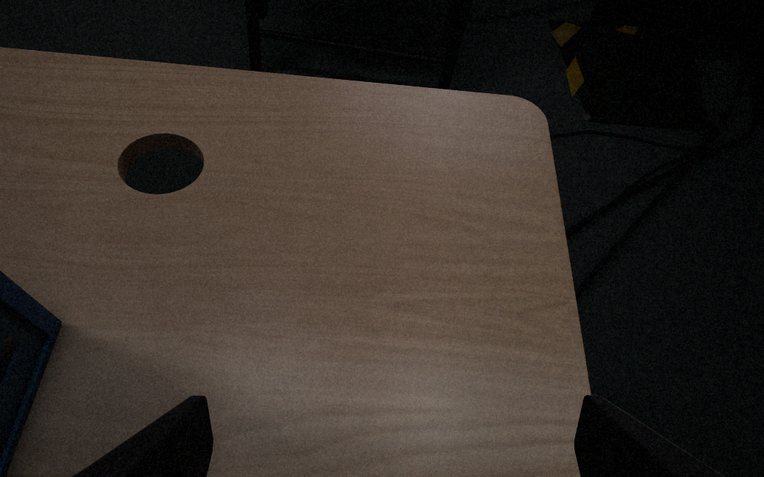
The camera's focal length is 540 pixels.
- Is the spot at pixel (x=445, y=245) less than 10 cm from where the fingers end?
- No.
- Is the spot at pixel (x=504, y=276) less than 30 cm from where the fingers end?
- Yes.
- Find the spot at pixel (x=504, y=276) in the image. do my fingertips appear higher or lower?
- Lower.
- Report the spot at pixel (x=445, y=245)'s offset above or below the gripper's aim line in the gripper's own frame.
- Down 6.1 cm.
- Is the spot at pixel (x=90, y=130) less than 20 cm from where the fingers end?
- No.
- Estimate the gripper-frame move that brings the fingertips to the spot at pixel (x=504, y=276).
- Right 6.7 cm, down 7.5 cm, forward 19.2 cm.
